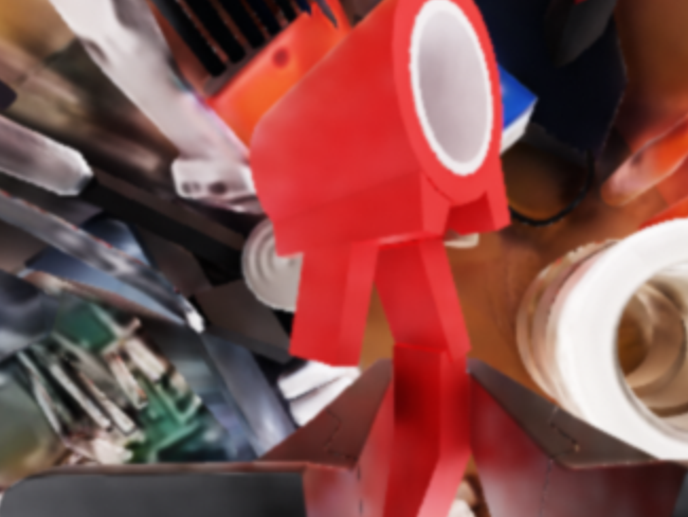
Prompt: Please determine whether the red plastic bracket seen at x=322, y=172 is closer to the camera than the orange rounded rod seen at x=629, y=174.
Response: yes

Prompt: Please determine whether the spot at x=104, y=39 is closer to the camera than the spot at x=92, y=100.
Response: yes

Prompt: Please determine whether the spot at x=132, y=357 is closer to the camera than the spot at x=657, y=308.
Response: yes

